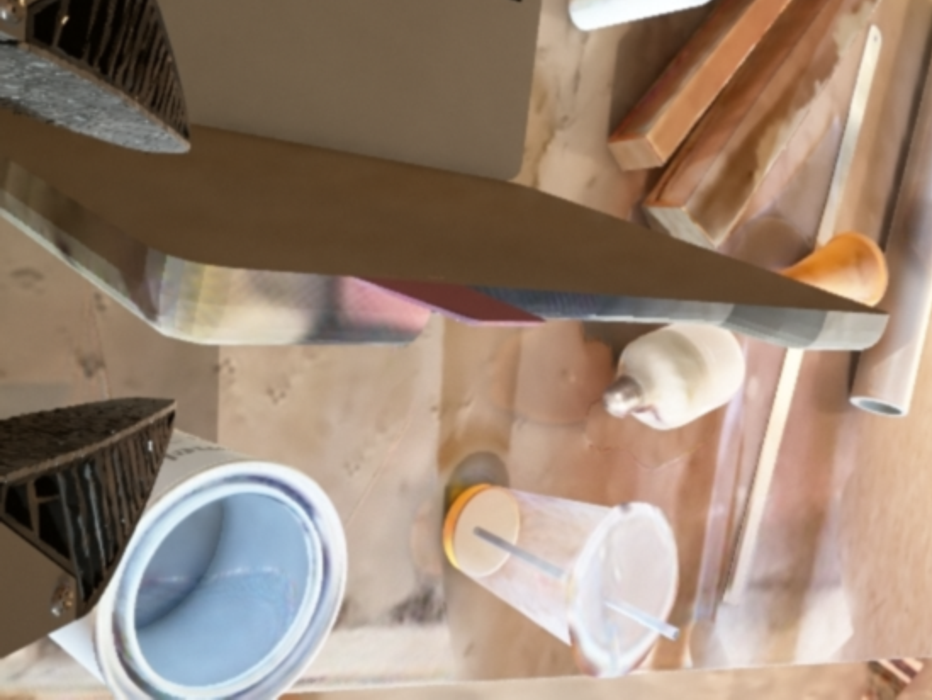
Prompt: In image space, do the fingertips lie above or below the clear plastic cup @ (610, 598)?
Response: above

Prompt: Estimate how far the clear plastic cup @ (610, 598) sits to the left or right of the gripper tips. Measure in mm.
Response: 90 mm right

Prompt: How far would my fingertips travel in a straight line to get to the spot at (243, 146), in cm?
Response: 20.6 cm

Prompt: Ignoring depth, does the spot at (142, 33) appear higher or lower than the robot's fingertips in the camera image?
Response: higher

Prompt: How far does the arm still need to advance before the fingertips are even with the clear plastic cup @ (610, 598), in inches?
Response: 13.6 in

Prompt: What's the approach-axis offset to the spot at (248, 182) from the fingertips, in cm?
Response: 10.5 cm

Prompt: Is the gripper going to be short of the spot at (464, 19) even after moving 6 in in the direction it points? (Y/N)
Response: Y

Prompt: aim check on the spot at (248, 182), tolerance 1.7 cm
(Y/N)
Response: N

